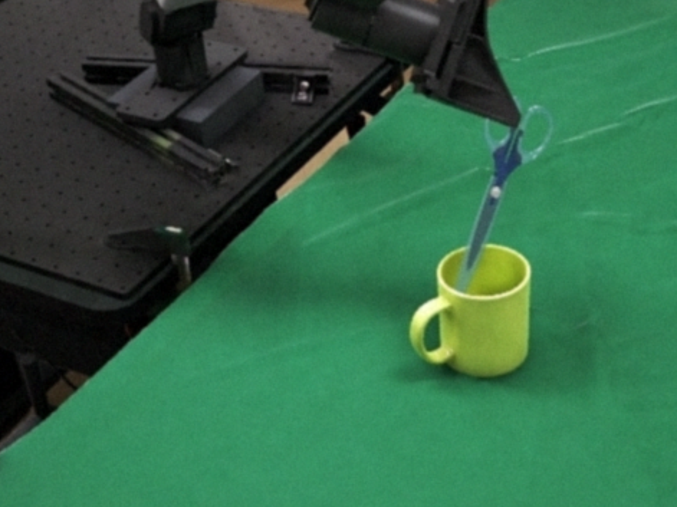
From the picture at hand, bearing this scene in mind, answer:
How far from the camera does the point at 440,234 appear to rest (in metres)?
1.487

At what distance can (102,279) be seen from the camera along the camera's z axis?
145.5 centimetres

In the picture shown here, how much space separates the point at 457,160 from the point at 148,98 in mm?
383

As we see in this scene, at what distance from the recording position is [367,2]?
45.62 inches

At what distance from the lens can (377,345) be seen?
52.82 inches

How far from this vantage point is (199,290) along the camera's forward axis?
4.707ft

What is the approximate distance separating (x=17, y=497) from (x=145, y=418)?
14.0cm

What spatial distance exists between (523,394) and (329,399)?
0.180 m

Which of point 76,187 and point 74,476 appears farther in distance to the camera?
point 76,187

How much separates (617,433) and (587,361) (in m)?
0.103

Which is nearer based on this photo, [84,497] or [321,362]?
[84,497]

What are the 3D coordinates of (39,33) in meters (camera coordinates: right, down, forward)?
(-0.423, -0.311, 1.956)

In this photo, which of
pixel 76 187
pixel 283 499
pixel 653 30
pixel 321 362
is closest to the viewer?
pixel 283 499

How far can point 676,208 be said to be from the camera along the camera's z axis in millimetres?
1499

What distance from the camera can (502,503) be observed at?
115.7 cm

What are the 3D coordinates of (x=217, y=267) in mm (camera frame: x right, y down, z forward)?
(-128, 15, 1463)

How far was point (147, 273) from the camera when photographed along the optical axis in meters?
1.458
